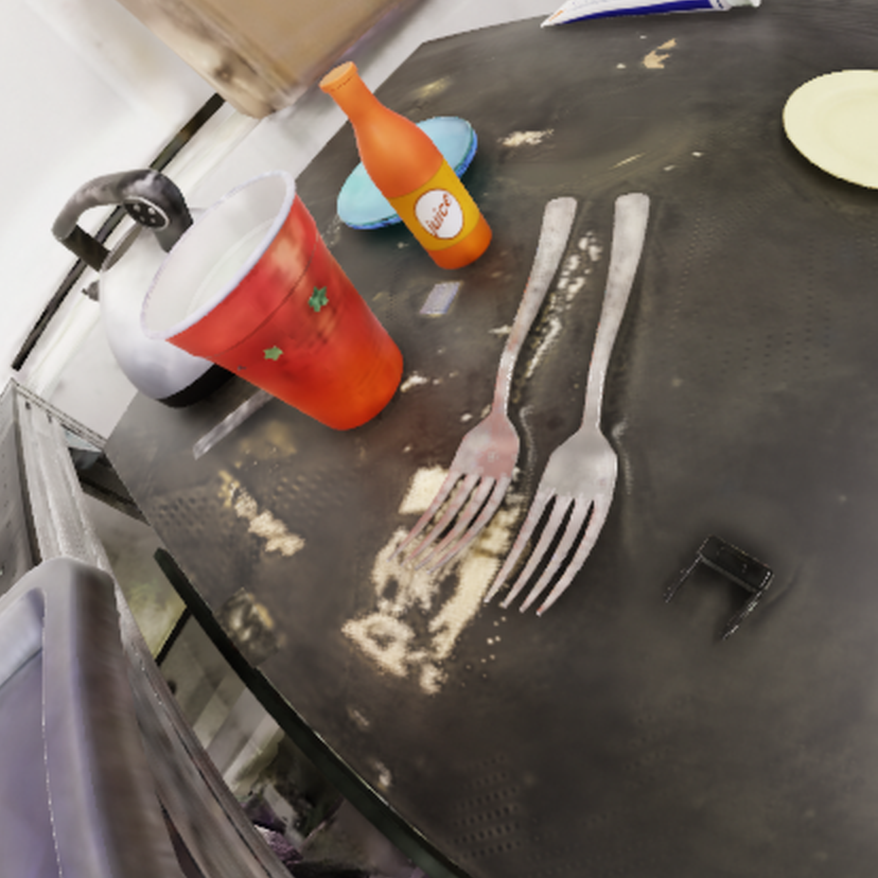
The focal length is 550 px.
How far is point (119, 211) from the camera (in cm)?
74.2
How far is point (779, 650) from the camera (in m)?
0.113
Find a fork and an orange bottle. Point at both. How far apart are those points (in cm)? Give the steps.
Fork: pixel (497, 442), depth ≈ 19.7 cm
Orange bottle: pixel (401, 166), depth ≈ 21.6 cm
Offset in the image plane ≈ 11.7 cm
Depth offset = 21.6 - 19.7 = 1.9 cm
Distance = √(offset in the image plane² + depth offset²) = √(11.7² + 1.9²) = 11.9 cm
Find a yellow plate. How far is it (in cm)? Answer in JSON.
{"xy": [872, 147], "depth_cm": 16.3}
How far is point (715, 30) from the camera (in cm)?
26.2
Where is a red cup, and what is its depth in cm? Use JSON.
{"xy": [202, 297], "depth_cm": 22.2}
